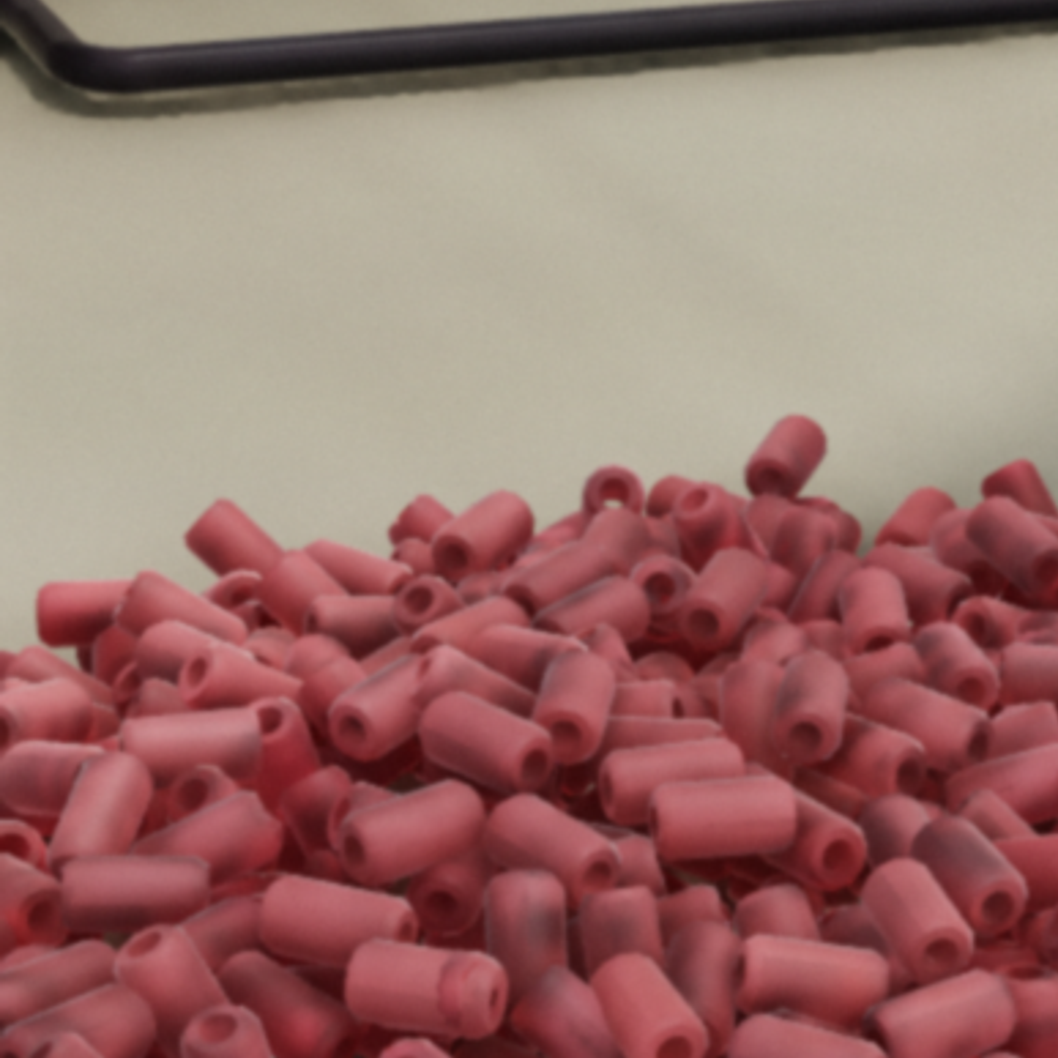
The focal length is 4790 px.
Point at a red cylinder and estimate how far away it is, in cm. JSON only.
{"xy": [958, 747], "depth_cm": 38.3}
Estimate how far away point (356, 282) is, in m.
0.511
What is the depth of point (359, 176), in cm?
54.1
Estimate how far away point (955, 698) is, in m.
0.400
